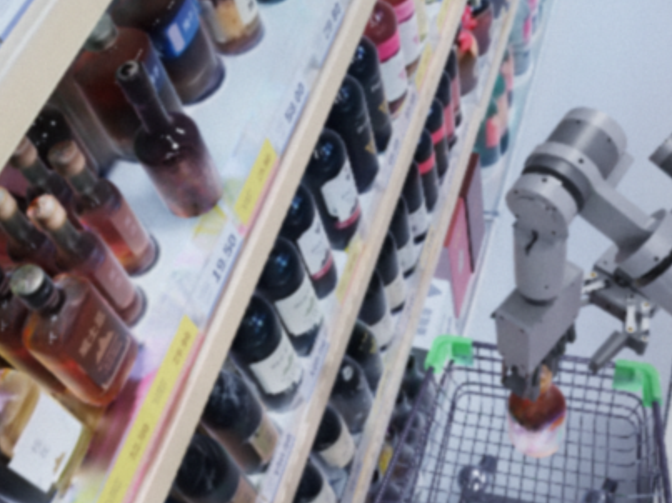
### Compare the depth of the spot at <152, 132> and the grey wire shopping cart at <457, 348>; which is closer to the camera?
the spot at <152, 132>

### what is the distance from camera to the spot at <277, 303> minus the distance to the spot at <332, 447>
-313 millimetres

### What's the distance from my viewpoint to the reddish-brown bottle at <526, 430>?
1046 millimetres

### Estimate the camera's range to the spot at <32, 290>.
634 millimetres

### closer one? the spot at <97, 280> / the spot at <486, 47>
the spot at <97, 280>

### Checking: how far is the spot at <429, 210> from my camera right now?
1747 millimetres

